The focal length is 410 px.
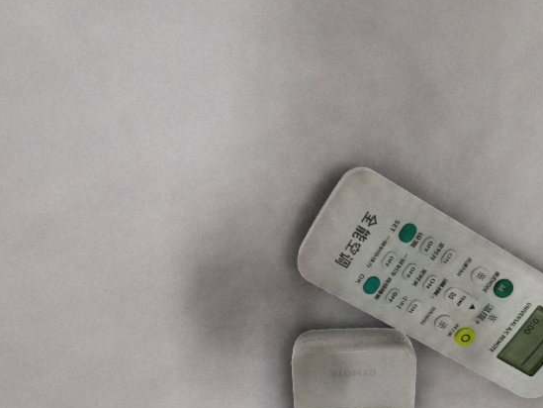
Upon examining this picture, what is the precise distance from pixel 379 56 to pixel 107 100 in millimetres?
107

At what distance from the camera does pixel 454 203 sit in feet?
0.53

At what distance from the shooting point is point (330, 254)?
15.1cm

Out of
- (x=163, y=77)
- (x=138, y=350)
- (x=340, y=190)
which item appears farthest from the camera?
(x=138, y=350)

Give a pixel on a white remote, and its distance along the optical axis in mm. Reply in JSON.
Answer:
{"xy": [354, 386], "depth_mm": 166}

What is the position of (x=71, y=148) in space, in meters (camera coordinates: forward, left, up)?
(0.179, 0.078, 0.021)

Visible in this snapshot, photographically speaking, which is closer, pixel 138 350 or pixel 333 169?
pixel 333 169

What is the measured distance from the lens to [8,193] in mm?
187

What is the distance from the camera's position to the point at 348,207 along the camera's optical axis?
0.15m

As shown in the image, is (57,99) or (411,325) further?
(57,99)

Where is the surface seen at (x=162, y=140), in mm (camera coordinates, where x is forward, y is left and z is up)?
(174, 42, 24)

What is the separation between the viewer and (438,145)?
15.9cm

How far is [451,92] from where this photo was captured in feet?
0.51

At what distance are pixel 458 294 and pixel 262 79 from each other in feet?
0.37

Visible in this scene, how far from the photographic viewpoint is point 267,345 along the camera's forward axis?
0.611 feet

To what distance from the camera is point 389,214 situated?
146mm

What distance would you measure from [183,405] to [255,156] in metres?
0.13

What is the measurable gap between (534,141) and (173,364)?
18.8cm
